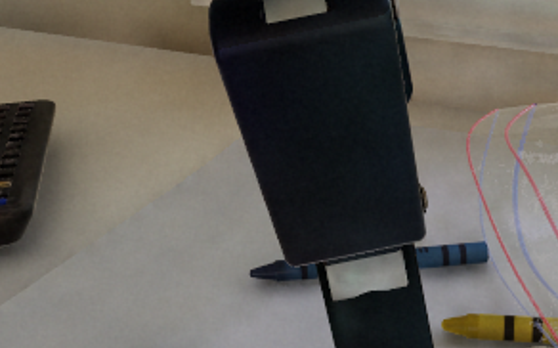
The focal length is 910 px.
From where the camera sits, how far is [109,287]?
0.34 metres

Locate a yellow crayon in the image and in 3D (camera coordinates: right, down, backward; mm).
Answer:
[516,331], at (74, 49, -280)

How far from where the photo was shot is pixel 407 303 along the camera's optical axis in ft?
0.66

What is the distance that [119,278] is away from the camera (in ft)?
1.12

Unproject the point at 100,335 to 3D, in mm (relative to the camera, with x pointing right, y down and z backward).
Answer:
(-57, 52, -309)

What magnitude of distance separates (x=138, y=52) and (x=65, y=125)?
0.437ft

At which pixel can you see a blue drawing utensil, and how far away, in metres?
(450, 257), 0.325 metres

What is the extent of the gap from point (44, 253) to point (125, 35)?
0.974 ft

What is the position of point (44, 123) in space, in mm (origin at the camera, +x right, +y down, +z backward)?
(-110, -25, -452)

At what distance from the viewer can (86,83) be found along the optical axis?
566mm

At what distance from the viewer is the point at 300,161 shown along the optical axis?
151 millimetres

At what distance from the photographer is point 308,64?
0.14 m

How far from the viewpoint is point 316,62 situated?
0.14 m

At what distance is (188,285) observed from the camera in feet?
1.09
